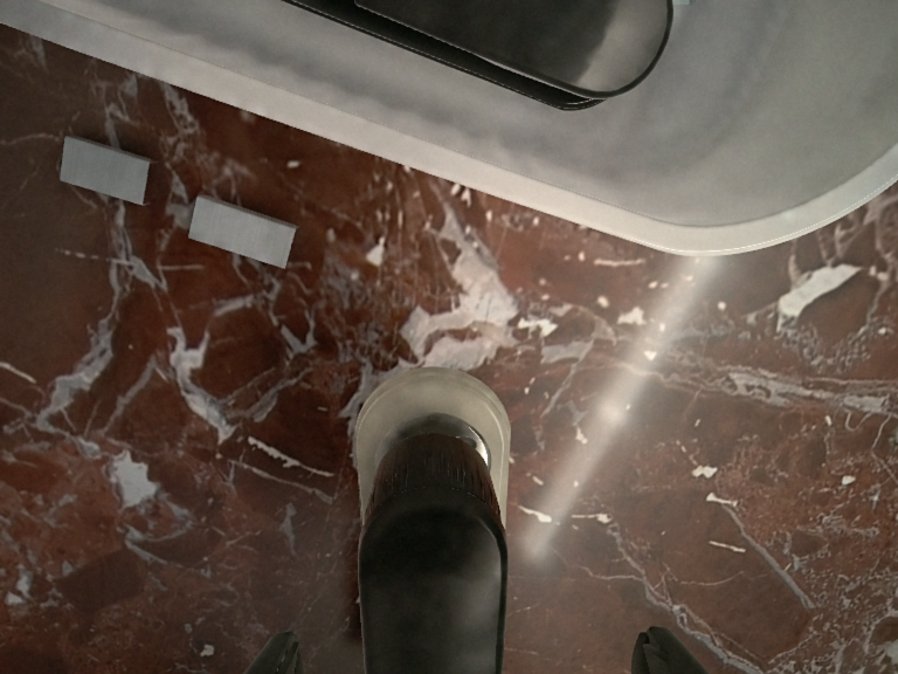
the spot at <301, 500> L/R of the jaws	left
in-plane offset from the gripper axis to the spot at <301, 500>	2.2 inches left; 2.2 inches down
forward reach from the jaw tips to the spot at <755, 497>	4.2 inches
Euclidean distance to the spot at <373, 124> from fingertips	3.8 inches
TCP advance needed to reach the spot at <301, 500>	4.0 inches
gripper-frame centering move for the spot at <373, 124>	0.6 inches left; 3.0 inches up
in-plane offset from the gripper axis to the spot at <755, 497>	4.5 inches right; 2.4 inches down
